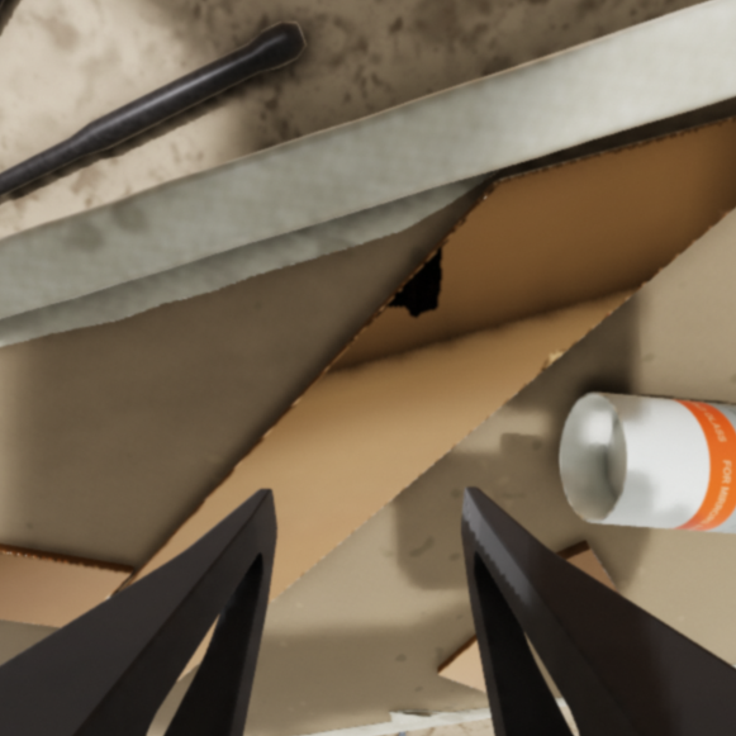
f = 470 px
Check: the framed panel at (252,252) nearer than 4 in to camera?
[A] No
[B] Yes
A

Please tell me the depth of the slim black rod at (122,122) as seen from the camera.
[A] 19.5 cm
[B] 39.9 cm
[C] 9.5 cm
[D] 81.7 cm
A

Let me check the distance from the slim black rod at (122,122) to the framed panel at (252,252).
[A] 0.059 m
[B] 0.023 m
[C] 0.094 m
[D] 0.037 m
C

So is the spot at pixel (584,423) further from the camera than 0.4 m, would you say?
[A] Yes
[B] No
B

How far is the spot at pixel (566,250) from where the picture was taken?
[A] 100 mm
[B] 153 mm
B

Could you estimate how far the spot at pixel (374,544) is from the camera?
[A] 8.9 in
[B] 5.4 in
A

